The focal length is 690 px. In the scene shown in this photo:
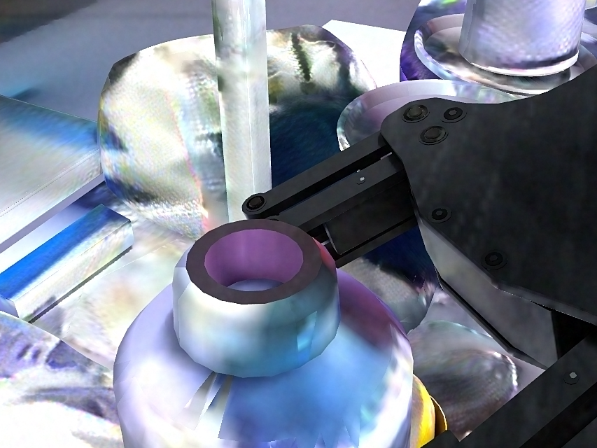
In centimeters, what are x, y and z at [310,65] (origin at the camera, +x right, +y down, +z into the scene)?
(1.5, -19.7, 85.7)

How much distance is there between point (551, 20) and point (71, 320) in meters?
0.523

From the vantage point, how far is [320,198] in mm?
158

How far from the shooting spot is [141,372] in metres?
0.113

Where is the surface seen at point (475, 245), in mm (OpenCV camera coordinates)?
(33, 4, 130)

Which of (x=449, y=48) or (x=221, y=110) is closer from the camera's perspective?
(x=449, y=48)

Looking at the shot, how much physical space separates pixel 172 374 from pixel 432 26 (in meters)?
0.440

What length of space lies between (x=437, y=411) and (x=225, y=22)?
34.8 cm

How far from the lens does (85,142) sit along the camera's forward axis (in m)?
0.900

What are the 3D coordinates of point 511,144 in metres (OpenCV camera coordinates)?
(0.044, -0.017, 0.145)

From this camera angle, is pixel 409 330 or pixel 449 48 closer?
pixel 449 48

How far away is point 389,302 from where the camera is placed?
2.037 ft

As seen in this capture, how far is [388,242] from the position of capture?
2.123ft

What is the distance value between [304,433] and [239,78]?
506 millimetres

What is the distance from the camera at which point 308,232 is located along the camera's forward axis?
174 mm

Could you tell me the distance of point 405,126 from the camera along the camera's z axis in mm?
162

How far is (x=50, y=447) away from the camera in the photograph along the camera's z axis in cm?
51.8

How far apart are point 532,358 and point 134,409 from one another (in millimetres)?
75

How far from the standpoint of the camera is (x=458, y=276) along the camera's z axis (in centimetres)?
14.3

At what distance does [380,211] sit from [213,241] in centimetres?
5.7

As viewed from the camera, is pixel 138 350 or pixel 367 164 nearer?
pixel 138 350

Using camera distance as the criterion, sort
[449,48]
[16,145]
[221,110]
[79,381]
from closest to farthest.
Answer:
1. [449,48]
2. [79,381]
3. [221,110]
4. [16,145]

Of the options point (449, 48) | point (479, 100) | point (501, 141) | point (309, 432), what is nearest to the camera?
point (309, 432)
